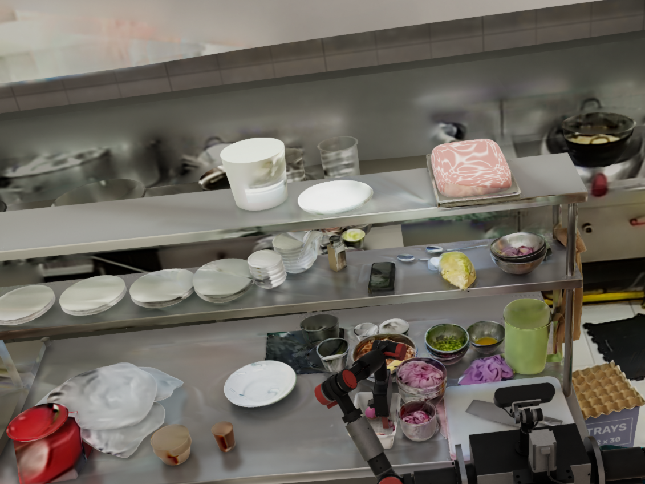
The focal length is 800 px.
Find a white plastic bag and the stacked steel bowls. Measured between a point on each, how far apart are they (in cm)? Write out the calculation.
White plastic bag: pixel (108, 398), depth: about 270.6 cm
Stacked steel bowls: pixel (514, 269), depth: about 239.4 cm
Difference in the image plane: about 138.5 cm
Depth difference = 270.6 - 239.4 = 31.2 cm
Straight-line distance = sqrt(difference in the image plane^2 + depth difference^2) = sqrt(138.5^2 + 31.2^2) = 142.0 cm
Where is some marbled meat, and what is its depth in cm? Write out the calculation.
Position in the image: (469, 164)
Edge pixels: (433, 172), (506, 163)
Size in the image = sqrt((506 - 433)^2 + (172 - 163)^2) = 74 px
Real size: about 21.5 cm
Distance from the camera = focal length * real size / size in the image = 800 * 21.5 / 74 = 232.4 cm
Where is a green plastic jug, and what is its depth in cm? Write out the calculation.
Position in the image: (524, 315)
Edge pixels: (534, 299), (534, 374)
Size in the image = 374 - 299 = 75 px
Real size: about 26.3 cm
Distance from the camera = focal length * real size / size in the image = 800 * 26.3 / 75 = 280.5 cm
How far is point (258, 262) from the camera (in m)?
2.54
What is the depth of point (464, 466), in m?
2.11
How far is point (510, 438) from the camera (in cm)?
215.3
